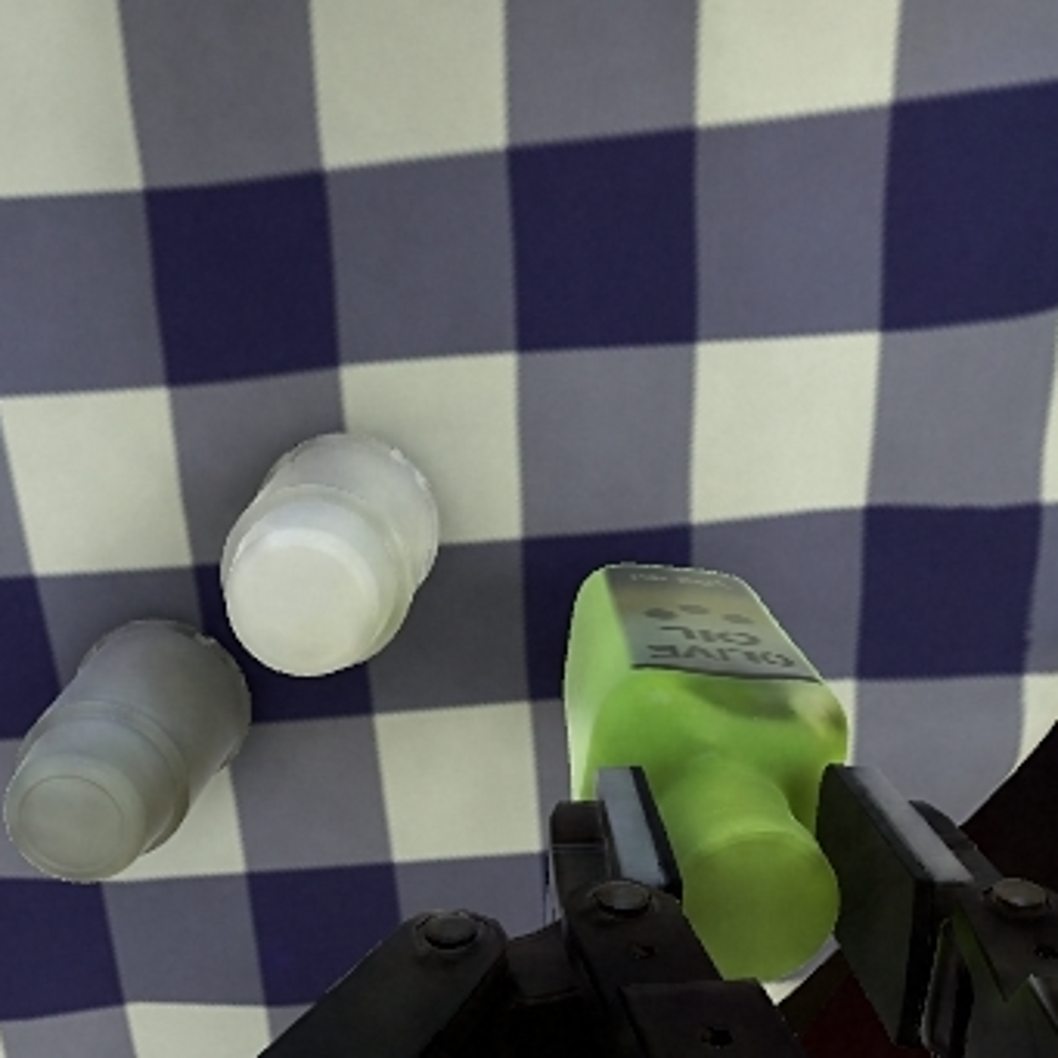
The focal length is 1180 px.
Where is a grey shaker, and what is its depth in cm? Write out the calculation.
Location: (125, 715)
Endpoints: (55, 701), (195, 805)
Size in the image = √((195 − 55)² + (805 − 701)²) = 174 px
Physical size ≈ 3.7 cm
Distance from the camera = focal length × physical size ÷ size in the image = 1180 × 3.7 ÷ 174 = 25.1 cm
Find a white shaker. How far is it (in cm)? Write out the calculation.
Location: (358, 581)
Endpoints: (250, 505), (409, 606)
Size in the image = √((409 − 250)² + (606 − 505)²) = 188 px
Physical size ≈ 3.7 cm
Distance from the camera = focal length × physical size ÷ size in the image = 1180 × 3.7 ÷ 188 = 23.2 cm
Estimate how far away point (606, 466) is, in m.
0.280
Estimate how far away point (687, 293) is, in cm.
26.5
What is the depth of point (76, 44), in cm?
25.2
